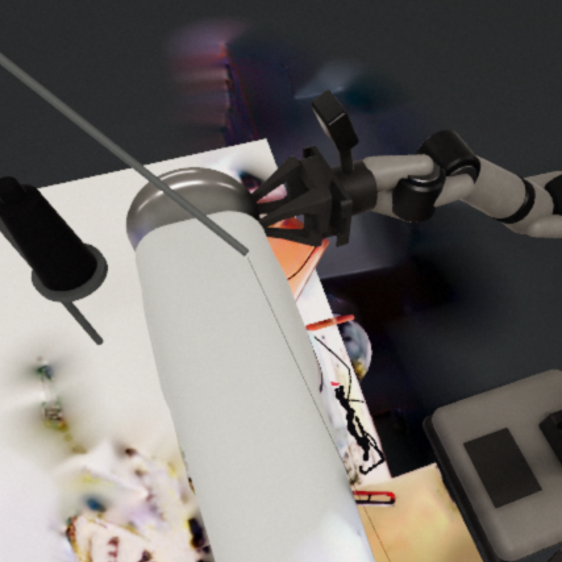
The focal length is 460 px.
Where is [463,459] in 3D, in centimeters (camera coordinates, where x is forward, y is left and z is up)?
(122.5, -53.1, -51.9)

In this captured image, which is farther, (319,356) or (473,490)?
(473,490)

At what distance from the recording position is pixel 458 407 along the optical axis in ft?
4.35

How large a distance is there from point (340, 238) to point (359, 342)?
0.84 meters

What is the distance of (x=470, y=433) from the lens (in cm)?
126.7

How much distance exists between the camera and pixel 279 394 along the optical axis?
1.113ft

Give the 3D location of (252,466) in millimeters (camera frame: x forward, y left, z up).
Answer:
(307, 20, -129)

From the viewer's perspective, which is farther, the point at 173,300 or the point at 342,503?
the point at 173,300

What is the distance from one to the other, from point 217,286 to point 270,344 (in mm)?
73

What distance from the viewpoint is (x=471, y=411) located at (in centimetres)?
131.1

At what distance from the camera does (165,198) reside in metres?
0.47

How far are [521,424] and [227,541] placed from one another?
49.99 inches

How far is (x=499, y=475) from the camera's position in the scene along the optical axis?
117.5 cm

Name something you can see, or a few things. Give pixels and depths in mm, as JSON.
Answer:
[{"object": "white sewing machine", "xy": [255, 457], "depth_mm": 310}, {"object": "thread cone", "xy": [69, 262], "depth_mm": 593}]

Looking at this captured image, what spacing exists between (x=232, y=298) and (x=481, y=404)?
118.9 cm

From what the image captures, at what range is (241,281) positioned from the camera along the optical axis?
408 mm

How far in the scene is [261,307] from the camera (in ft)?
1.29

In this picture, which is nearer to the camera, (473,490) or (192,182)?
(192,182)
